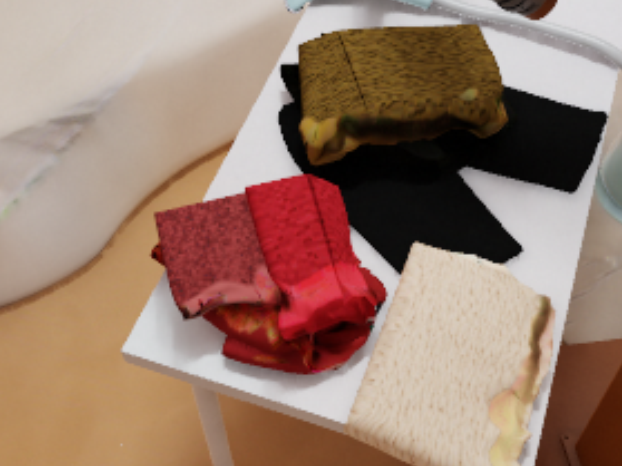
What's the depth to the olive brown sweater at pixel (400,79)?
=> 4.6 feet.
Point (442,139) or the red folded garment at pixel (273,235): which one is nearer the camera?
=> The red folded garment at pixel (273,235).
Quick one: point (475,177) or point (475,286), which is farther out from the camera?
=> Point (475,177).
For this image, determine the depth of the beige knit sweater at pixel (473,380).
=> 3.8 feet.
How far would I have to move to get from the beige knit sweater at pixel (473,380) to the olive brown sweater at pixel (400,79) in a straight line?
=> 1.7 feet.
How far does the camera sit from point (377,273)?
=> 4.4 feet.
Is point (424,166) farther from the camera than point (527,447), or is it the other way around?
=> Point (424,166).
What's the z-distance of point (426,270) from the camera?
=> 4.1 feet.
